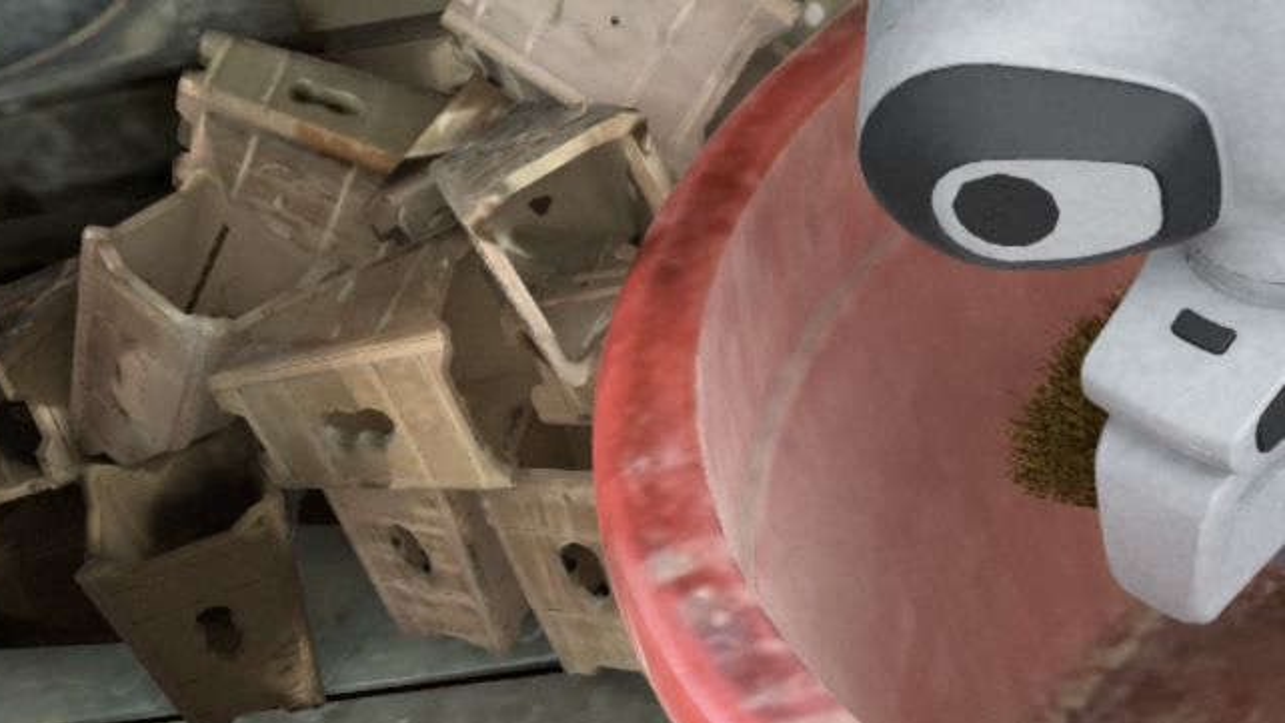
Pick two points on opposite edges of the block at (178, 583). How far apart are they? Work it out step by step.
Actual span ≈ 9.2 cm
Edges: (94, 603), (297, 557)
Span in pixels = √((297 - 94)² + (603 - 557)²) = 208 px
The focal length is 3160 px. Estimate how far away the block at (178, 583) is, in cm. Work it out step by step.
Depth = focal length × actual span / span in pixels = 3160 × 9.2 / 208 = 139.8 cm
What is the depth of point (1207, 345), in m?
0.997
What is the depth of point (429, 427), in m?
1.353
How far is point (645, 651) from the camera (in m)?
0.982
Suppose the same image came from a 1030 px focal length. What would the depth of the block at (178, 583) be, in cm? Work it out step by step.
Depth = focal length × actual span / span in pixels = 1030 × 9.2 / 208 = 45.6 cm
